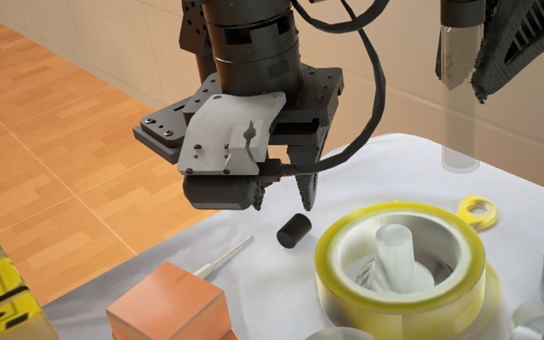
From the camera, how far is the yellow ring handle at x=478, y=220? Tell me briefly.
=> I'd say 51.1 centimetres.
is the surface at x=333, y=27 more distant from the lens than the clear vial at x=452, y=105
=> Yes
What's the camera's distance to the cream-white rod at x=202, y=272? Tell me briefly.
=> 49.9 centimetres or so.
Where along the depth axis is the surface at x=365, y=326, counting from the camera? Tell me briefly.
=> Estimated at 41.9 centimetres.
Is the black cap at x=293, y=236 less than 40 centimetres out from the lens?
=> No
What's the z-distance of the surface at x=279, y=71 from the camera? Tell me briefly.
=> Approximately 42.3 centimetres.
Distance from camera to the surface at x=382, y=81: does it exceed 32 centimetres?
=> Yes
